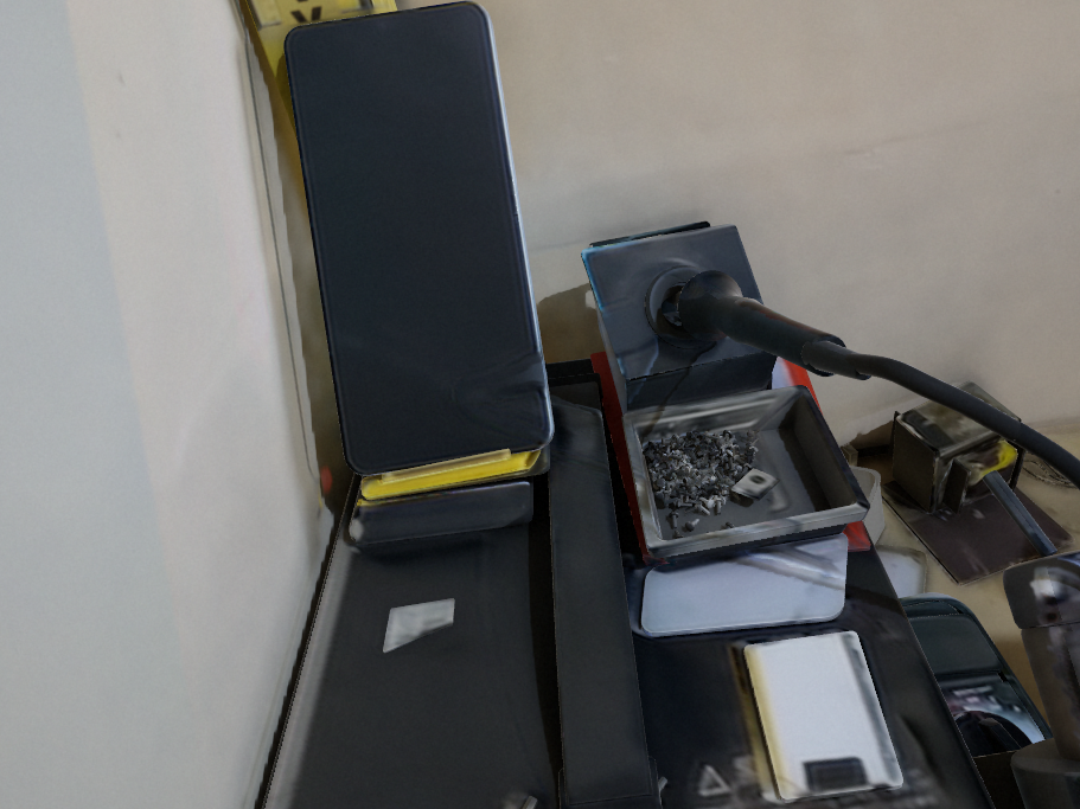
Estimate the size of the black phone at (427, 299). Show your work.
True size ≈ 17.2 cm
Opposite edges: (384, 13), (451, 459)
Apparent size = √((451 - 384)² + (459 - 13)²) = 451 px
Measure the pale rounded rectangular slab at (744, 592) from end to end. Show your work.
True size ≈ 7.0 cm
Opposite edges: (642, 610), (846, 575)
Apparent size = √((846 - 642)² + (610 - 575)²) = 207 px
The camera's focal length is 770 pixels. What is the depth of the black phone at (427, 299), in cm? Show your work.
Distance = focal length × true size / apparent size = 770 × 17.2 / 451 = 29.4 cm
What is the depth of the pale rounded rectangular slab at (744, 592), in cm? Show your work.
Distance = focal length × true size / apparent size = 770 × 7.0 / 207 = 26.0 cm
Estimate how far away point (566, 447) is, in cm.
30.8
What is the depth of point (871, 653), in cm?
24.0
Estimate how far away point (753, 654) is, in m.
0.24
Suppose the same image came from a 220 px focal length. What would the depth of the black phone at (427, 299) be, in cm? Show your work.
Distance = focal length × true size / apparent size = 220 × 17.2 / 451 = 8.4 cm
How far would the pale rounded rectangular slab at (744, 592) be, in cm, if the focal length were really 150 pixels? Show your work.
Distance = focal length × true size / apparent size = 150 × 7.0 / 207 = 5.1 cm
